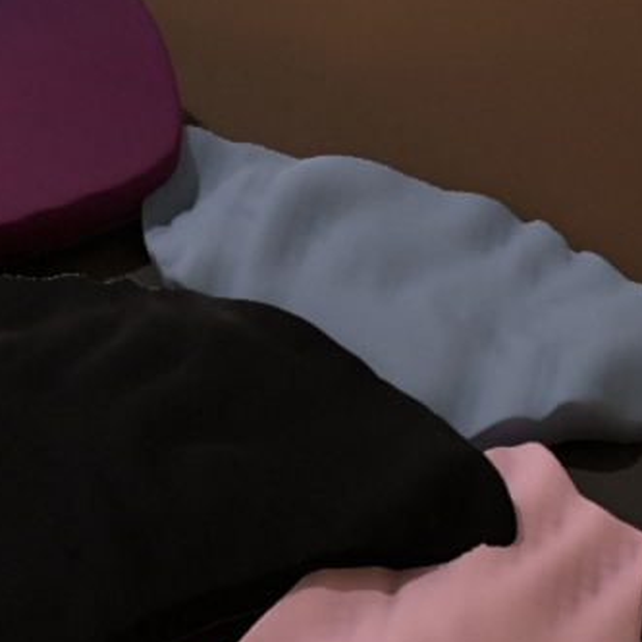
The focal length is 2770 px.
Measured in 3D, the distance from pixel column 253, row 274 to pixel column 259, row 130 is 0.18m.
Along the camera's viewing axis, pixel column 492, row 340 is 1.28m out.
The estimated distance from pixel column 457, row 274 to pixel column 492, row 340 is 0.05m.
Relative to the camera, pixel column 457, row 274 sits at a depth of 1.31m.
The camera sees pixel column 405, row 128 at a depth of 1.43m.
